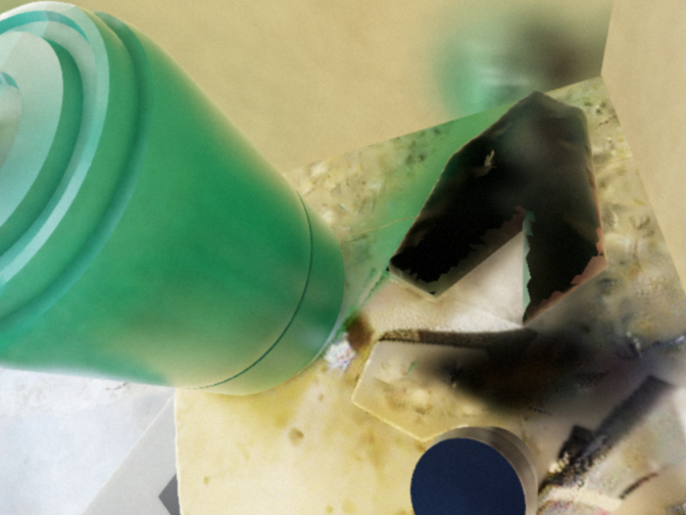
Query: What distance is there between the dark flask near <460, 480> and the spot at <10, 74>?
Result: They're about 36 centimeters apart.
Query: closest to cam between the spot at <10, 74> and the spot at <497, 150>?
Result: It's the spot at <10, 74>.
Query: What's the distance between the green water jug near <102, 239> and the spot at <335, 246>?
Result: Somewhere around 33 centimeters.
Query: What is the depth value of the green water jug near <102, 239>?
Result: Maybe 27 centimeters.
